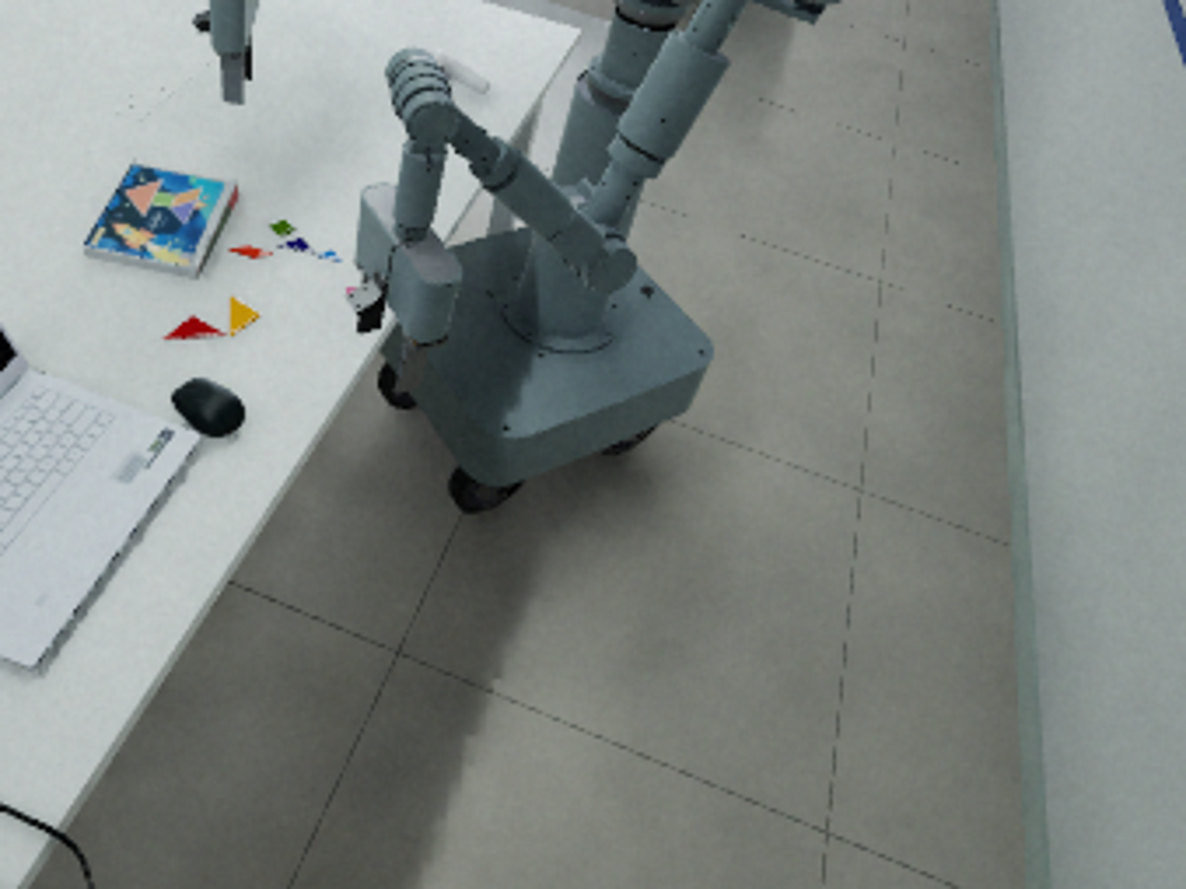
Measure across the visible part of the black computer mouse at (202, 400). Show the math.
True span ~ 8.6 cm
Edge pixels: (185, 383), (234, 431)
Apparent span = sqrt((234 - 185)**2 + (431 - 383)**2) = 69 px
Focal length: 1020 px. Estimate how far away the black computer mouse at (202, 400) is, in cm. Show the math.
Distance from the camera = focal length * true span / apparent span = 1020 * 8.6 / 69 = 127.1 cm
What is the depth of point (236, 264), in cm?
143.5
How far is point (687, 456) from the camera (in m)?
2.298
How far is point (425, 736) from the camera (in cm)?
175.4
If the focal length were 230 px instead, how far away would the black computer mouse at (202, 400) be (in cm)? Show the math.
Distance from the camera = focal length * true span / apparent span = 230 * 8.6 / 69 = 28.7 cm
